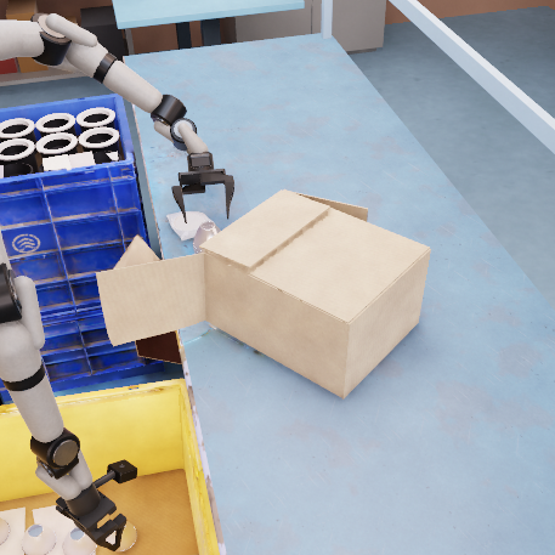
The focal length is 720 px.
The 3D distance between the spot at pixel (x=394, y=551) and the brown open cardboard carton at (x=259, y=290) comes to forty-eight centimetres.
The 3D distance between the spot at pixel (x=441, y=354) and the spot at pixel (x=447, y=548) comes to forty centimetres.
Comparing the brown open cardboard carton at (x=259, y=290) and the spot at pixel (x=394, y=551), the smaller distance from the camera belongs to the spot at pixel (x=394, y=551).
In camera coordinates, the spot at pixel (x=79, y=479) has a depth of one hundred twenty-two centimetres.
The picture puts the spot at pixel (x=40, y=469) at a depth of one hundred nineteen centimetres.
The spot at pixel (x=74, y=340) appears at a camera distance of two hundred twenty-five centimetres.
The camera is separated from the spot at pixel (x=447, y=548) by one hundred one centimetres.
